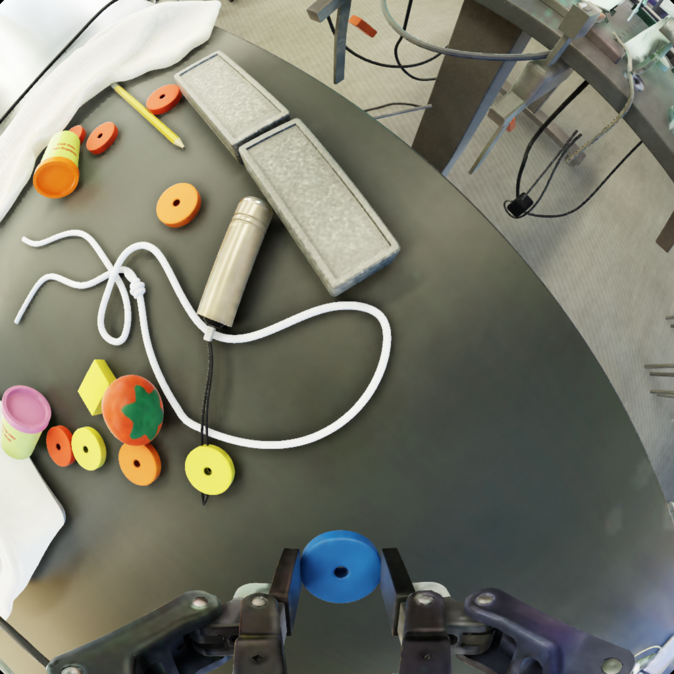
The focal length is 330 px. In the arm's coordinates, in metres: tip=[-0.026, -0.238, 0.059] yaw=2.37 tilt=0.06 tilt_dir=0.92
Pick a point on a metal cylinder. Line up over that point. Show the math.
Metal cylinder: pixel (248, 226)
Where the gripper would land: (338, 490)
Error right in the image ≈ -0.056 m
Error up in the image ≈ 0.175 m
Image right, in the arm's axes = (cos(yaw), sin(yaw)) = (cos(2.37), sin(2.37)) = (-0.717, 0.697)
Image up, in the arm's axes = (-sin(yaw), cos(yaw)) = (-0.697, -0.717)
Move = error right · image right + error up · image up = -0.056 · (-0.717, 0.697) + 0.175 · (-0.697, -0.717) = (-0.082, -0.165) m
Target = tip + move = (-0.026, -0.238) + (-0.082, -0.165) = (-0.108, -0.403) m
Distance to move = √((-0.082)² + (-0.165)²) = 0.184 m
Lined up before the move (within 0.02 m)? 0.184 ≥ 0.02, so no
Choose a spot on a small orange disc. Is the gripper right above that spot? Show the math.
Small orange disc: pixel (134, 460)
Where the gripper would land: (338, 490)
Error right in the image ≈ -0.151 m
Error up in the image ≈ 0.015 m
Image right, in the arm's axes = (cos(yaw), sin(yaw)) = (cos(2.37), sin(2.37)) = (-0.717, 0.697)
Image up, in the arm's axes = (-sin(yaw), cos(yaw)) = (-0.697, -0.717)
Move = error right · image right + error up · image up = -0.151 · (-0.717, 0.697) + 0.015 · (-0.697, -0.717) = (0.098, -0.116) m
Target = tip + move = (-0.026, -0.238) + (0.098, -0.116) = (0.072, -0.354) m
Distance to move = √(0.098² + (-0.116)²) = 0.152 m
Lined up (within 0.02 m)? 0.152 ≥ 0.02, so no
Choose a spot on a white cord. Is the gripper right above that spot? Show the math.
White cord: pixel (114, 275)
Where the gripper would land: (338, 490)
Error right in the image ≈ -0.168 m
Error up in the image ≈ 0.153 m
Image right, in the arm's axes = (cos(yaw), sin(yaw)) = (cos(2.37), sin(2.37)) = (-0.717, 0.697)
Image up, in the arm's axes = (-sin(yaw), cos(yaw)) = (-0.697, -0.717)
Move = error right · image right + error up · image up = -0.168 · (-0.717, 0.697) + 0.153 · (-0.697, -0.717) = (0.014, -0.227) m
Target = tip + move = (-0.026, -0.238) + (0.014, -0.227) = (-0.012, -0.465) m
Distance to move = √(0.014² + (-0.227)²) = 0.227 m
Lined up (within 0.02 m)? 0.227 ≥ 0.02, so no
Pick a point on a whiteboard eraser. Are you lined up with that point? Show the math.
Whiteboard eraser: pixel (232, 116)
Where the gripper would land: (338, 490)
Error right in the image ≈ -0.078 m
Error up in the image ≈ 0.271 m
Image right, in the arm's axes = (cos(yaw), sin(yaw)) = (cos(2.37), sin(2.37)) = (-0.717, 0.697)
Image up, in the arm's axes = (-sin(yaw), cos(yaw)) = (-0.697, -0.717)
Move = error right · image right + error up · image up = -0.078 · (-0.717, 0.697) + 0.271 · (-0.697, -0.717) = (-0.133, -0.249) m
Target = tip + move = (-0.026, -0.238) + (-0.133, -0.249) = (-0.159, -0.487) m
Distance to move = √((-0.133)² + (-0.249)²) = 0.282 m
Lined up (within 0.02 m)? 0.282 ≥ 0.02, so no
